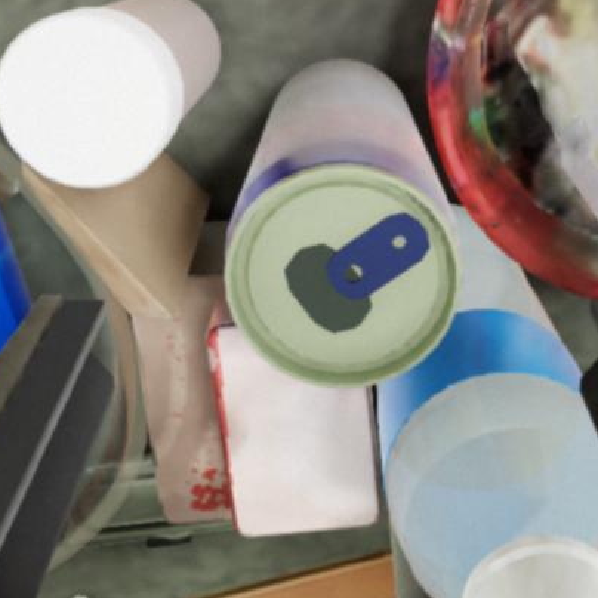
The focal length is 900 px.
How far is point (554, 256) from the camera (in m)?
0.336
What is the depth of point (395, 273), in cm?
20.7
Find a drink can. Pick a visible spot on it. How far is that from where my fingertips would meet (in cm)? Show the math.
Where the fingertips would meet: at (346, 297), depth ≈ 18.9 cm
Drink can: at (342, 240), depth ≈ 20.7 cm
Ahead = object depth − fingertip depth = 20.7 − 18.9 = 1.8 cm
Right of the fingertips ≈ -0.1 cm
Down from the fingertips ≈ -1.1 cm
Distance = √(ahead² + right² + down²) = √(1.8² + (-0.1)² + (-1.1)²) = 2.1 cm
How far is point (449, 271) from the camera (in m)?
0.210
